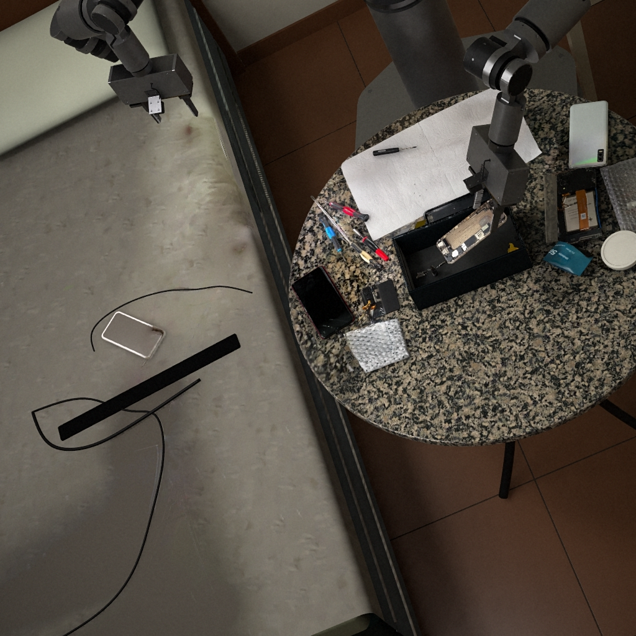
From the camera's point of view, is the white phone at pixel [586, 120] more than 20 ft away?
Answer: no
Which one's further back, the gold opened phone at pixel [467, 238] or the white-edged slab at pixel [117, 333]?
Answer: white-edged slab
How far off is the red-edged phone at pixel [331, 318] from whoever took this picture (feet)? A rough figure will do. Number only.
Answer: 7
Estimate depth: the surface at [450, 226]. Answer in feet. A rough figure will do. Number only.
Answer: 7
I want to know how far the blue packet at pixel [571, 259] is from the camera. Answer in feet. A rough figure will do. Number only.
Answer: 7
